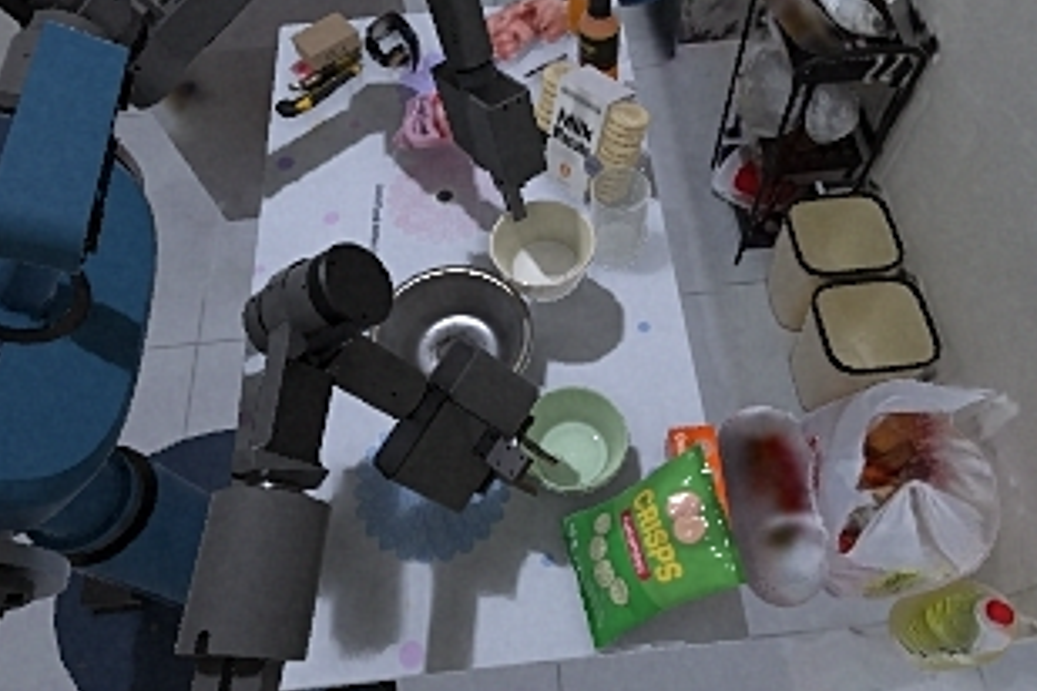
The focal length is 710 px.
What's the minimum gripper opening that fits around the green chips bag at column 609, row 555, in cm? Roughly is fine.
12cm.

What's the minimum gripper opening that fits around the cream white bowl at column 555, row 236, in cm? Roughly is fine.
11cm.

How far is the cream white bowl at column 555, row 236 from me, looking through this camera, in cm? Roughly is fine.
83cm.

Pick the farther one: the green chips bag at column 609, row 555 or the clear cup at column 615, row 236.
The clear cup.

